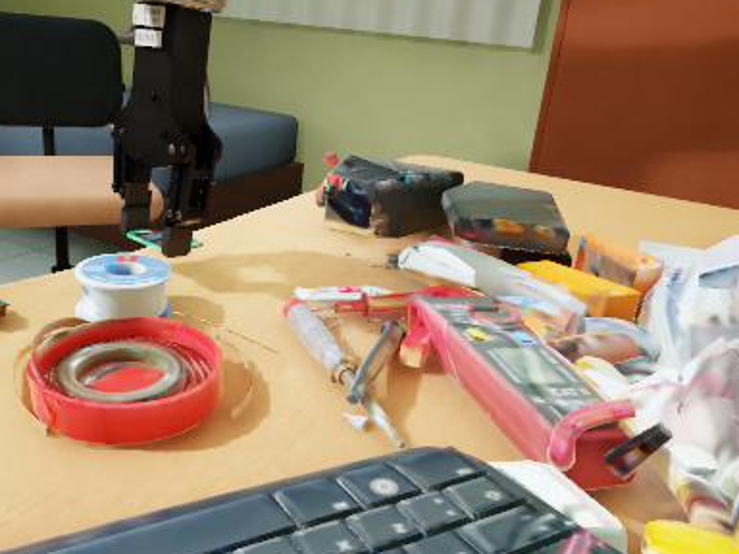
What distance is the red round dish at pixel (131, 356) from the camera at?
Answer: 32.9cm
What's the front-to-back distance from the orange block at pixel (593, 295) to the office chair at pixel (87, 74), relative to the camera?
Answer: 130.3cm
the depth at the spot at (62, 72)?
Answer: 170.4cm
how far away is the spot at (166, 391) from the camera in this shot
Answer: 29.7cm
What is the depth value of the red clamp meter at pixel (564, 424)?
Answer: 25.7cm
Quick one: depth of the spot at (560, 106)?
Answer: 139.4cm
